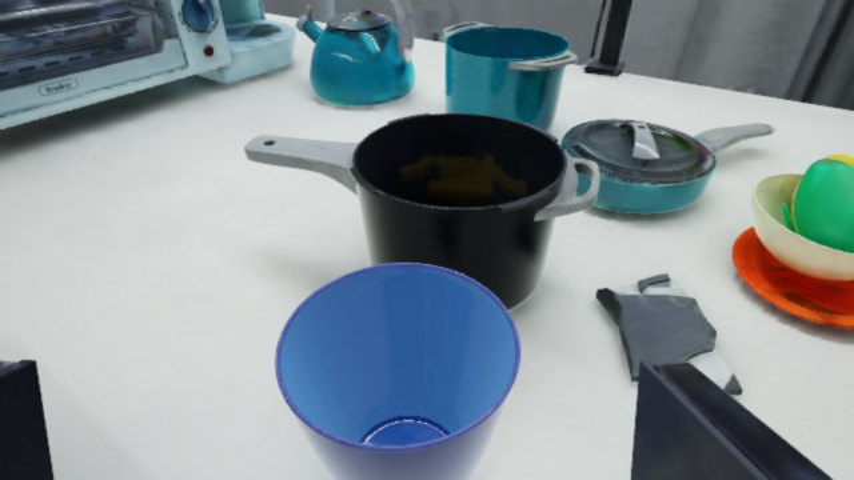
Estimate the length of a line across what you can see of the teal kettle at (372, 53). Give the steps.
Physical size ≈ 11.1 cm
Endpoints: (310, 57), (412, 51)
Size in the image = sqrt((412 - 310)^2 + (57 - 51)^2) = 102 px
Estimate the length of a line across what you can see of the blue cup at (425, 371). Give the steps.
Physical size ≈ 7.8 cm
Endpoints: (274, 371), (517, 371)
Size in the image = 517 - 274 = 243 px
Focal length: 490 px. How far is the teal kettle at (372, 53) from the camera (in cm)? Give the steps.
Distance from the camera = focal length * physical size / size in the image = 490 * 11.1 / 102 = 53.3 cm
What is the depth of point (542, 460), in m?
0.210
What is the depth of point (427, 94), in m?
0.575
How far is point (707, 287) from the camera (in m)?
0.299
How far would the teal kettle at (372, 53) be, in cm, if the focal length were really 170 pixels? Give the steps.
Distance from the camera = focal length * physical size / size in the image = 170 * 11.1 / 102 = 18.5 cm
